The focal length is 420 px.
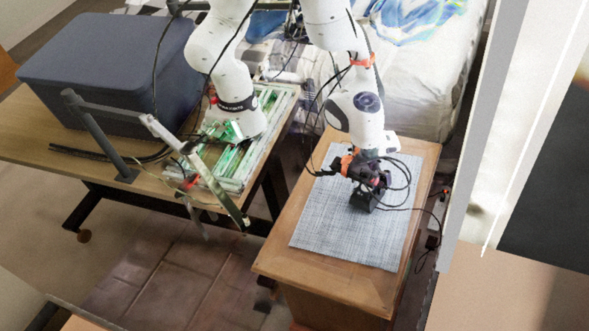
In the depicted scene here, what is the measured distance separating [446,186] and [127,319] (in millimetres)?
1629

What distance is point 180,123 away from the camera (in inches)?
59.31

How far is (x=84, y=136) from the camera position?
1.583 m

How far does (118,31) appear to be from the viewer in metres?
1.508

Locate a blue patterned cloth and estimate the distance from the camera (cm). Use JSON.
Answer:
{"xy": [405, 14], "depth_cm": 190.2}

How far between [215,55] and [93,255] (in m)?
1.515

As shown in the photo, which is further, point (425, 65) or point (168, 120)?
point (425, 65)

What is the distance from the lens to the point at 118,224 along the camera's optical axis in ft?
7.362

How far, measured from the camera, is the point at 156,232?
7.122ft

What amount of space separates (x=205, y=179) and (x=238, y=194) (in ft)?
1.391

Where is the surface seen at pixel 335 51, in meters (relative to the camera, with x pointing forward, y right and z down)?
(0.984, 0.096, -0.267)

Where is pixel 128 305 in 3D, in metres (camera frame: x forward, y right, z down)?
(1.920, -0.761, 0.644)

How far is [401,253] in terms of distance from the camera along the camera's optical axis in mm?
1188

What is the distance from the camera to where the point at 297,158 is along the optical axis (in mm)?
2362

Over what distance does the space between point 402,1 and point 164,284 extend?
1.741 metres

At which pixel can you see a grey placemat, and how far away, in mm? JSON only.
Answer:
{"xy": [320, 228], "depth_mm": 1285}

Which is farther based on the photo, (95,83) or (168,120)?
(168,120)

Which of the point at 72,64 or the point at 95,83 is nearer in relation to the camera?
the point at 95,83

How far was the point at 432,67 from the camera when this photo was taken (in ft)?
5.471
